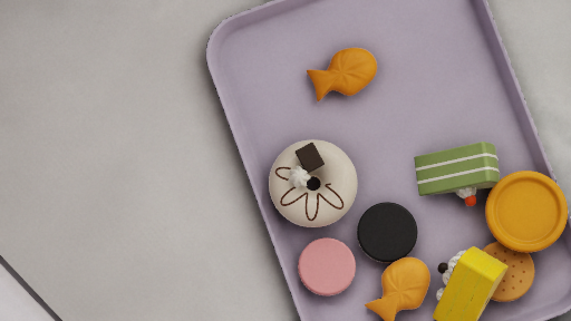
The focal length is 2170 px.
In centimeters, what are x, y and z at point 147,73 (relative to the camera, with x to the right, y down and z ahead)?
(-10.9, -6.9, 171.4)

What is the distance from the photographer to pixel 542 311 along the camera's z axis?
167.9 centimetres

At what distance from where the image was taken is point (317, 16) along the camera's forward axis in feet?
5.635

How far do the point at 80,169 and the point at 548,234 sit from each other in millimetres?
367

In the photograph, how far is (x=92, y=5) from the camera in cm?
172.2

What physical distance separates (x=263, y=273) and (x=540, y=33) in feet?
0.951

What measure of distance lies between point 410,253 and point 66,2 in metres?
0.337

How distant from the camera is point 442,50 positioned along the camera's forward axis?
1.713 metres

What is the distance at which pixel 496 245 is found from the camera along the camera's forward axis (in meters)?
1.681

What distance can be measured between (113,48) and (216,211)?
154 mm

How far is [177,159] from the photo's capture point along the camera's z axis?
170.3cm

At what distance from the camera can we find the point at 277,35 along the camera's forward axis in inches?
67.53

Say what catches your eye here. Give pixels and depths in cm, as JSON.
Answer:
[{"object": "orange round disc", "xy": [519, 201], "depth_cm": 167.5}, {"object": "pink macaron", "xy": [332, 256], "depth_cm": 167.8}, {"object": "small orange pastry", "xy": [344, 74], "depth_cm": 169.6}, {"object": "black cookie", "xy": [376, 239], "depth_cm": 168.0}, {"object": "green striped pastry", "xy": [444, 172], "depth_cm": 168.2}]

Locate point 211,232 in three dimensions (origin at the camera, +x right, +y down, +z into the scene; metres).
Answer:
(-0.058, 0.056, 1.695)

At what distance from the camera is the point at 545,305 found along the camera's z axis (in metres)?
1.683
